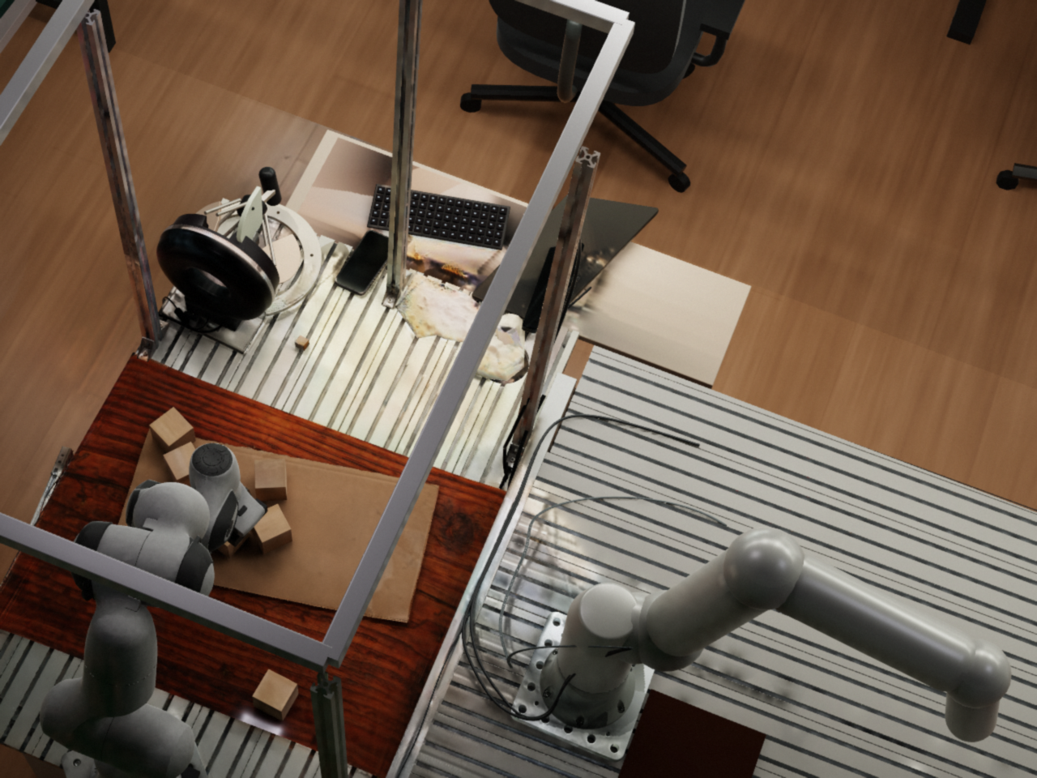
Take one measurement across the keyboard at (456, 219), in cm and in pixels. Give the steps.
True size ≈ 10.0 cm
Opposite edges: (453, 242), (460, 197)
Apparent size = √((460 − 453)² + (242 − 197)²) = 46 px
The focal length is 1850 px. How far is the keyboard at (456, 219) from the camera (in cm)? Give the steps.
Depth = focal length × true size ÷ apparent size = 1850 × 10.0 ÷ 46 = 402.2 cm
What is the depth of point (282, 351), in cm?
371.9
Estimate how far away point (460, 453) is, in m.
3.64
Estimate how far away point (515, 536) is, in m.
3.49
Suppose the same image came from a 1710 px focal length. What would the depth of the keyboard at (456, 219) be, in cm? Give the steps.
Depth = focal length × true size ÷ apparent size = 1710 × 10.0 ÷ 46 = 371.7 cm
